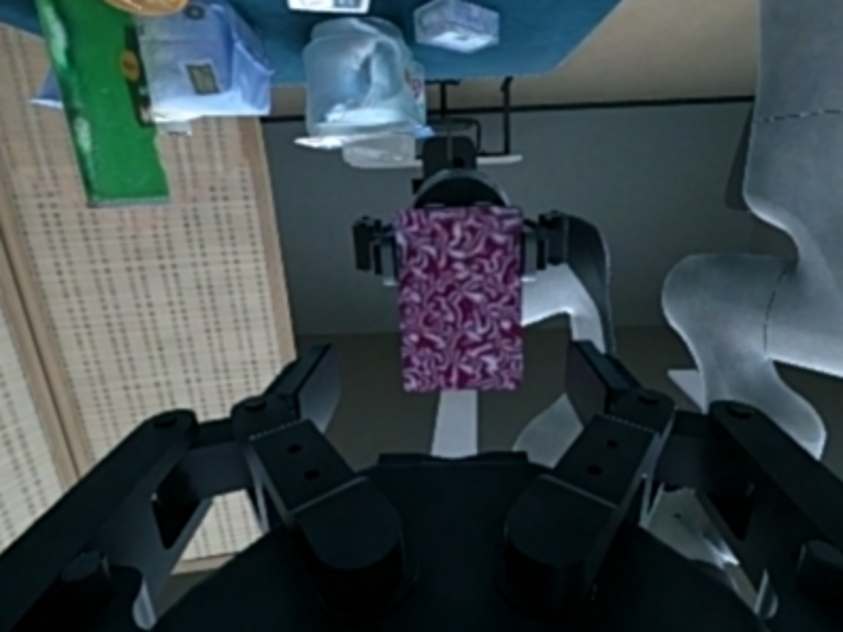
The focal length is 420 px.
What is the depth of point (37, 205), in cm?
83.1
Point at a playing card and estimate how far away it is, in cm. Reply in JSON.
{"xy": [437, 333], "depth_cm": 20.0}
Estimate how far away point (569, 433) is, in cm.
45.3
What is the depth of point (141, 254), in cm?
88.6
